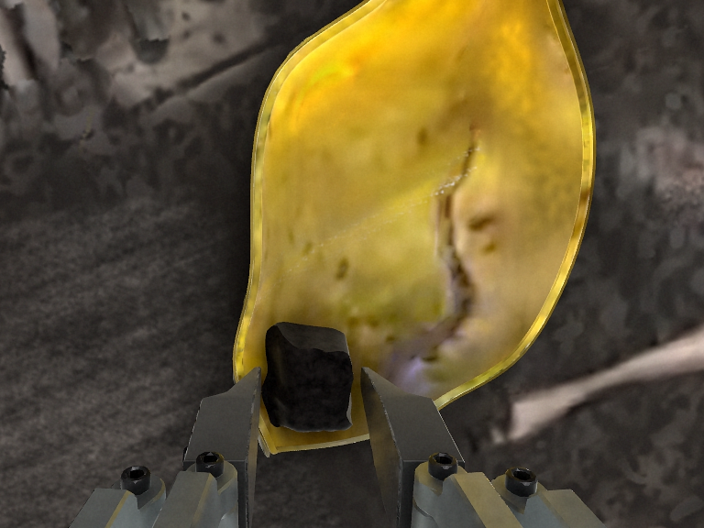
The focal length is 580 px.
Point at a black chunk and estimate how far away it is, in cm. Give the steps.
Position in the image: (311, 369)
Edge pixels: (306, 431), (308, 325)
Apparent span = sqrt((308 - 306)^2 + (431 - 325)^2) = 106 px
True span: about 3.1 cm
Distance from the camera = focal length * true span / apparent span = 580 * 3.1 / 106 = 17.0 cm
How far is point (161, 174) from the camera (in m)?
0.173
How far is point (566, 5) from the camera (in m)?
0.161
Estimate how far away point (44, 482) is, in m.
0.201
